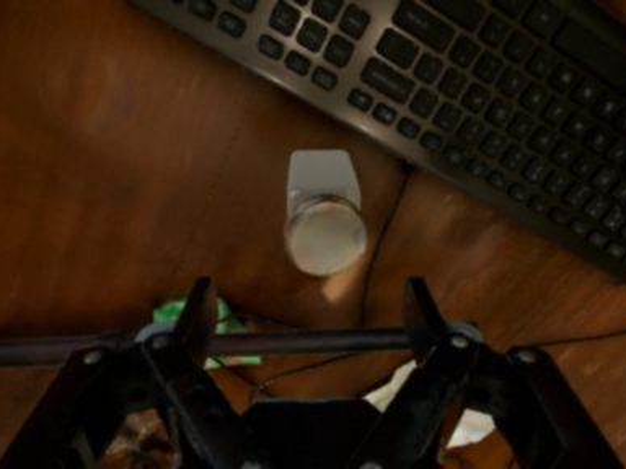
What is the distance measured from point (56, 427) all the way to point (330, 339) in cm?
23.7

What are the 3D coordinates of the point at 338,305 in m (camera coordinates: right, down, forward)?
(0.022, 0.062, 0.375)

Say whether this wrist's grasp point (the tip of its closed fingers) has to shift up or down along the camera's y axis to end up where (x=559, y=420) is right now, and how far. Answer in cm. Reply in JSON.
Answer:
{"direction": "down", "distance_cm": 2.6}

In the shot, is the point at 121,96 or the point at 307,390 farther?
the point at 307,390

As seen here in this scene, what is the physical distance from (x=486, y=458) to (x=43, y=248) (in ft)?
1.598

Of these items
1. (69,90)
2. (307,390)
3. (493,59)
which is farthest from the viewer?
(307,390)

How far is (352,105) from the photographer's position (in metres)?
0.279

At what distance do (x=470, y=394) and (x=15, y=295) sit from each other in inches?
15.18

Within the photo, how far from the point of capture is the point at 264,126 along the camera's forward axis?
1.004ft

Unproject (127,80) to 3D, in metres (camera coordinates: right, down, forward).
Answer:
(-0.127, -0.106, 0.291)

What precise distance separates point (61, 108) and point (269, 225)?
0.170 m

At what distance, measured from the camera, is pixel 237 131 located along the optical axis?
307mm

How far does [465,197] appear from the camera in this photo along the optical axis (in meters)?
0.332

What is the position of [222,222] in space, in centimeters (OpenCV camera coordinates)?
(-7.2, -1.0, 33.9)

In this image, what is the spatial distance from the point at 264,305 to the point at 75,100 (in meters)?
0.214

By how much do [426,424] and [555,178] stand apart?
0.261 meters

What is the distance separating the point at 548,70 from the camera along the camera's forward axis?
274mm

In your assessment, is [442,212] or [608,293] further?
[608,293]

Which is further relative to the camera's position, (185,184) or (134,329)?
(134,329)

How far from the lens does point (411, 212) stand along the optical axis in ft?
1.106

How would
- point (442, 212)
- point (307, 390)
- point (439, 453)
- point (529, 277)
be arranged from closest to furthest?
point (439, 453), point (442, 212), point (529, 277), point (307, 390)

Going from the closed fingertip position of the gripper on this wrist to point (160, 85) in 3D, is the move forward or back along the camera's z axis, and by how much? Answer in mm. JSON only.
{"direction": "forward", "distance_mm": 106}

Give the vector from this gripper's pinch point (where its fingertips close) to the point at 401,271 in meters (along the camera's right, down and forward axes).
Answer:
(0.076, 0.010, 0.174)

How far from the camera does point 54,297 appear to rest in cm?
36.8

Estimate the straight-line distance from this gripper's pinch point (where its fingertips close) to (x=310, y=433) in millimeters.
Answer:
86

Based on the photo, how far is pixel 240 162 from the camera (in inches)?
12.49

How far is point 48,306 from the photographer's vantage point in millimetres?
373
